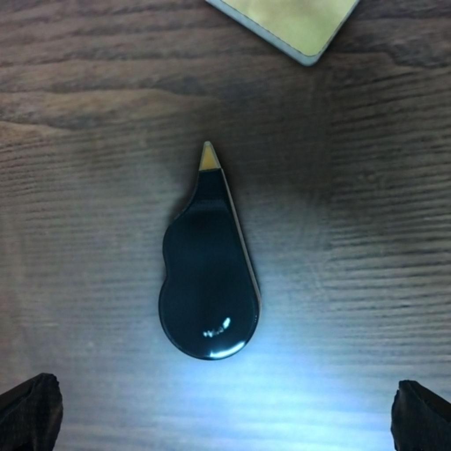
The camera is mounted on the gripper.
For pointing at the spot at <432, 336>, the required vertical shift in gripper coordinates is down.
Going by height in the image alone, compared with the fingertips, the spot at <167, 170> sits higher.
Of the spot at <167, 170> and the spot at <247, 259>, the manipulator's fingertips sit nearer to the spot at <247, 259>.
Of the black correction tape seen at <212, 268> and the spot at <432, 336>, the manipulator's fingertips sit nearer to the black correction tape seen at <212, 268>.
